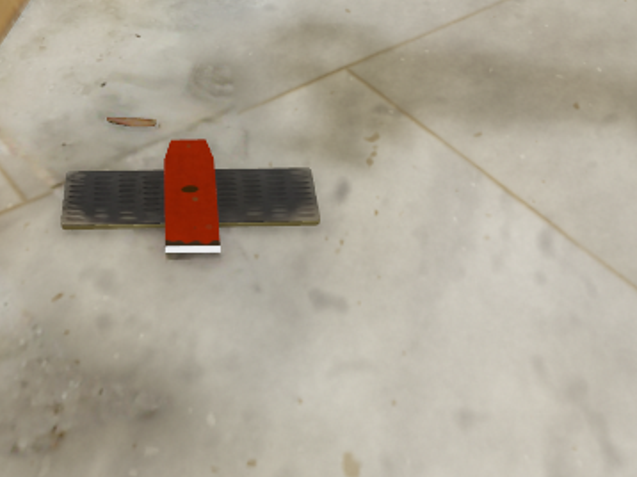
What's the straight distance from the sharpening stone at <93, 198> over to pixel <479, 202>? Use a full sentence. -> The sharpening stone at <93, 198> and pixel <479, 202> sit about 10.1 inches from each other.
quick q: the sharpening stone at <93, 198> farther from cam than pixel <271, 422>? -> Yes.
Is pixel <479, 202> nearer to the camera than pixel <200, 467>, or the other way round? Use a full sentence. -> Depth-wise, of pixel <200, 467> and pixel <479, 202>, the nearer is pixel <200, 467>.
Say whether pixel <162, 105> is located less than 10 inches from the camera that shot this. -> No.
Tell me which of pixel <198, 70> and pixel <392, 278> is more distant from the lens. Use a full sentence. -> Out of pixel <198, 70> and pixel <392, 278>, the one further from the camera is pixel <198, 70>.
What is the distance between the camera and pixel <634, 285>? Use a full sentence. -> From the viewpoint of this photo, pixel <634, 285> is 20.2 inches away.
Find the real distance, not the image one, between pixel <634, 285> and pixel <198, 70>. Use a full sentence. -> As the crow flies, pixel <634, 285> to pixel <198, 70> is 13.4 inches.
